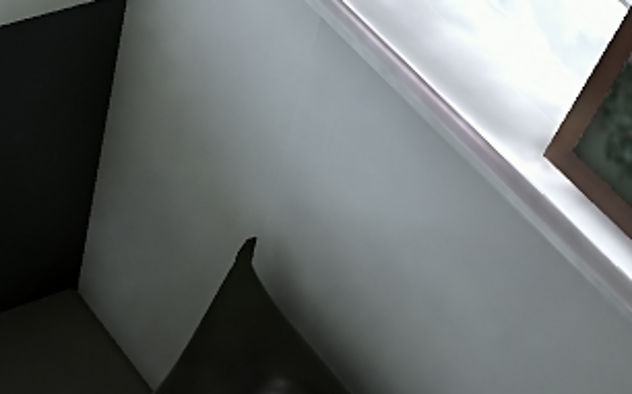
What distance is the spot at pixel x=246, y=296 from the camera at? Report lengths in meters. No need to be exact.
Answer: About 1.2 m
How far off is the spot at pixel x=38, y=122 from whoever took this picture? Report lengths in meters. No need to be exact.
Answer: About 1.4 m
What's the distance to the spot at pixel x=248, y=366 from the camera position? Report lengths in meters. No need to be exact.
Answer: About 1.2 m
Is the spot at pixel x=87, y=362 in excess of 0.7 m from the lens? (Y/N)
Answer: Y
